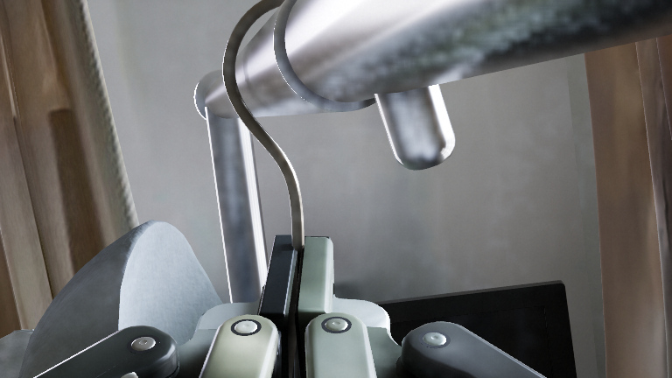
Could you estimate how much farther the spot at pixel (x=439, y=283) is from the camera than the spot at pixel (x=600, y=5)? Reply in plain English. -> Around 2.00 m, I think.
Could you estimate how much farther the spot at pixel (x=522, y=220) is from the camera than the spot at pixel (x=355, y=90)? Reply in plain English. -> Around 1.98 m, I think.
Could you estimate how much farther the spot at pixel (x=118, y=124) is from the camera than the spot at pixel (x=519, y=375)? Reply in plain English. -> Around 1.70 m, I think.
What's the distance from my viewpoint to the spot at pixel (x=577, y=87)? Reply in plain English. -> Looks like 2.04 m.
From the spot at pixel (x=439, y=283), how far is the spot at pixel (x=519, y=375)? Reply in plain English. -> That's roughly 1.93 m.
